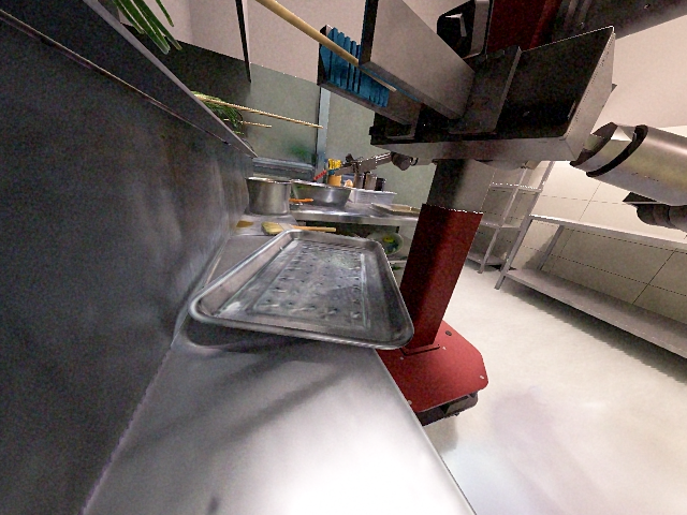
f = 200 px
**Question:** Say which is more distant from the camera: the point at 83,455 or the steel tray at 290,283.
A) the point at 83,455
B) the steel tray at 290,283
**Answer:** B

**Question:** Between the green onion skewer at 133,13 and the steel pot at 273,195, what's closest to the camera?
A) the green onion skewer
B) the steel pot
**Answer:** A

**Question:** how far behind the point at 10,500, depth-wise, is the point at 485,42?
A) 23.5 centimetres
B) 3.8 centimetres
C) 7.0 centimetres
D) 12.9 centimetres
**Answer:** C

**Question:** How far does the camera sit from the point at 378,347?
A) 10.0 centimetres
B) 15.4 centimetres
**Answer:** B

